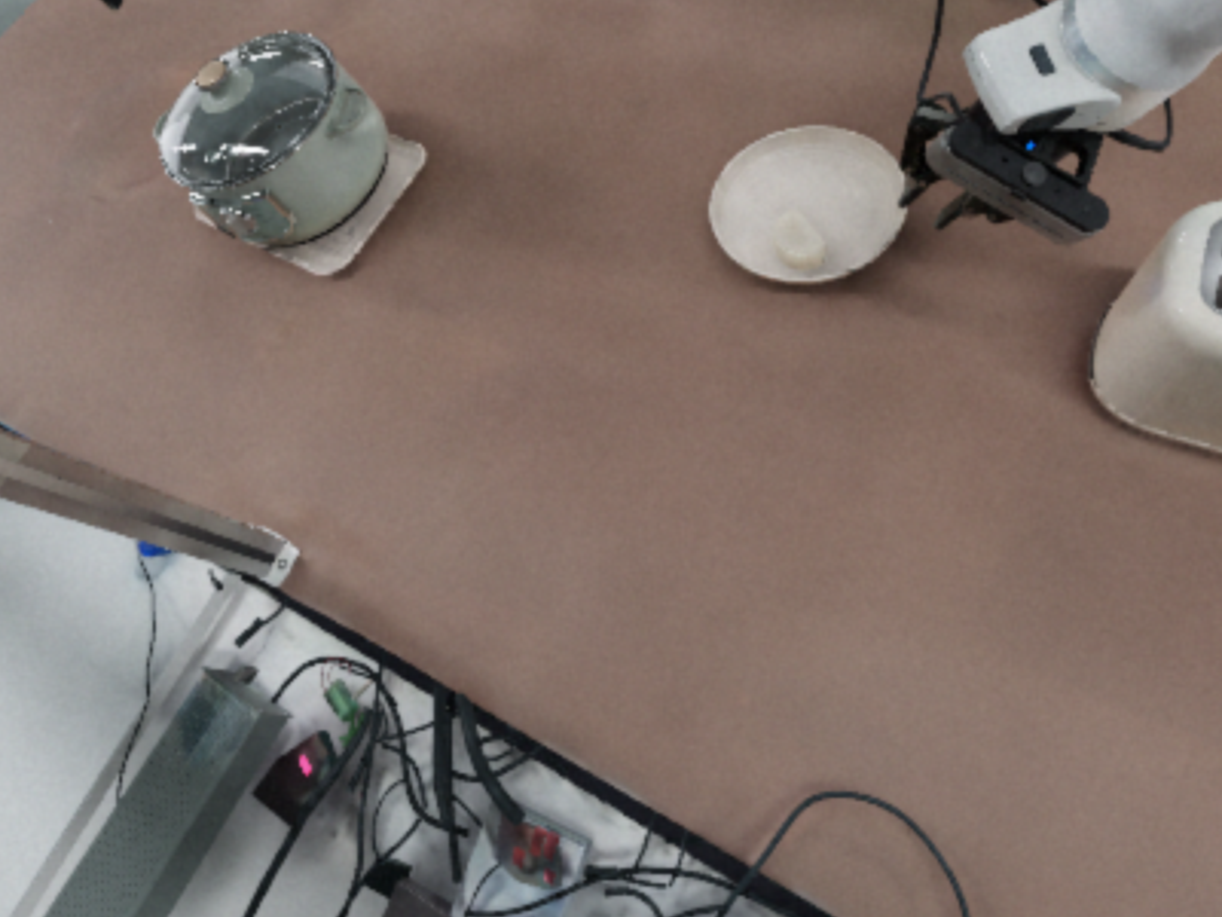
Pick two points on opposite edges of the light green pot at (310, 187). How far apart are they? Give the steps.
True size ~ 24.6 cm
Edges: (220, 229), (356, 82)
Apparent size = sqrt((356 - 220)**2 + (229 - 82)**2) = 200 px
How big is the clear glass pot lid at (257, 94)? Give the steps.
True size ~ 22.3 cm
Edges: (175, 177), (309, 43)
Apparent size = sqrt((309 - 175)**2 + (177 - 43)**2) = 190 px
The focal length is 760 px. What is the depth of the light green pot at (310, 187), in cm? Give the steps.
Depth = focal length * true size / apparent size = 760 * 24.6 / 200 = 93.5 cm
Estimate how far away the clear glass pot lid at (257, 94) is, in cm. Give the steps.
Depth = focal length * true size / apparent size = 760 * 22.3 / 190 = 89.2 cm
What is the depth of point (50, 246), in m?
1.13
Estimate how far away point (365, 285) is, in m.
0.93
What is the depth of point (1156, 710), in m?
0.55
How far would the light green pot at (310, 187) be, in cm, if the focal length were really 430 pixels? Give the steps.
Depth = focal length * true size / apparent size = 430 * 24.6 / 200 = 52.9 cm
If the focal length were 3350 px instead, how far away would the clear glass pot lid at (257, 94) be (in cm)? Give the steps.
Depth = focal length * true size / apparent size = 3350 * 22.3 / 190 = 393.2 cm
